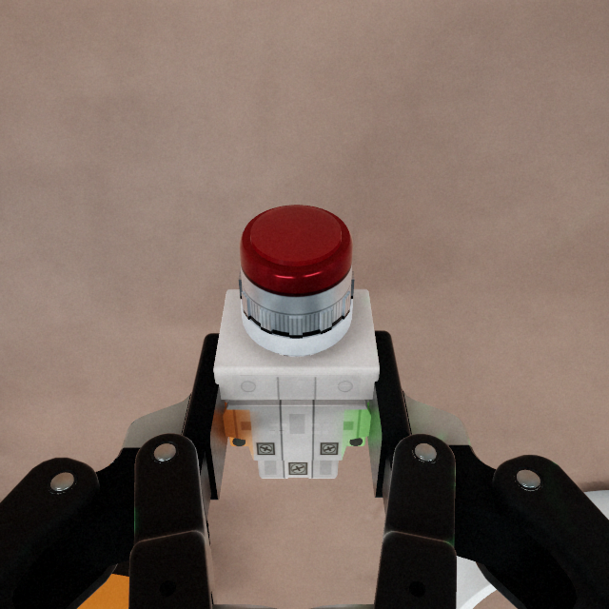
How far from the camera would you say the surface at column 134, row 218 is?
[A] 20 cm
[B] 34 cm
[A] 20 cm
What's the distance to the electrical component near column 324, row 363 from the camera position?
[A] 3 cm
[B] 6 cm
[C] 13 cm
[C] 13 cm
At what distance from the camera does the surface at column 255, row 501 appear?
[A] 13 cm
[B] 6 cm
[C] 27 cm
[C] 27 cm
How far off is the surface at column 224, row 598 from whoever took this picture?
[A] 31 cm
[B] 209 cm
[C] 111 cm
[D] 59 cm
[A] 31 cm
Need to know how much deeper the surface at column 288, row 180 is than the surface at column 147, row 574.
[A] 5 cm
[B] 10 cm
[B] 10 cm
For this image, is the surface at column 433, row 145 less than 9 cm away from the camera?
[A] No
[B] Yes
[A] No
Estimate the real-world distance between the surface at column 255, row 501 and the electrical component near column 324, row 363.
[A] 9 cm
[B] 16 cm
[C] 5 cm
[B] 16 cm
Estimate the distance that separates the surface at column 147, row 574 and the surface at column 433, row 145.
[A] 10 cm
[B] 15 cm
[B] 15 cm
